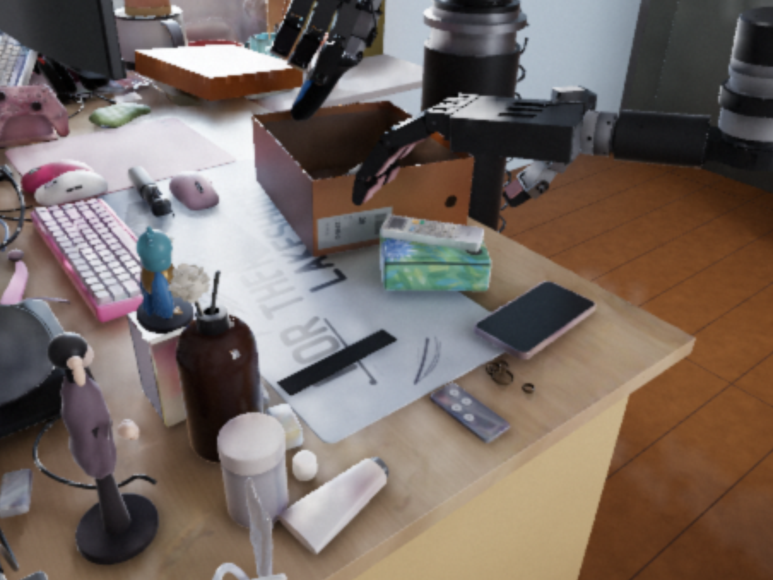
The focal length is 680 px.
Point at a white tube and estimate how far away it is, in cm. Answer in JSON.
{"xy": [336, 514], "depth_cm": 57.9}
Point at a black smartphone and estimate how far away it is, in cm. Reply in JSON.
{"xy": [539, 312], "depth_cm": 84.9}
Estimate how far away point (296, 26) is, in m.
0.984
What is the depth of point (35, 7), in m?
0.584
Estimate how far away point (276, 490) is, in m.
0.572
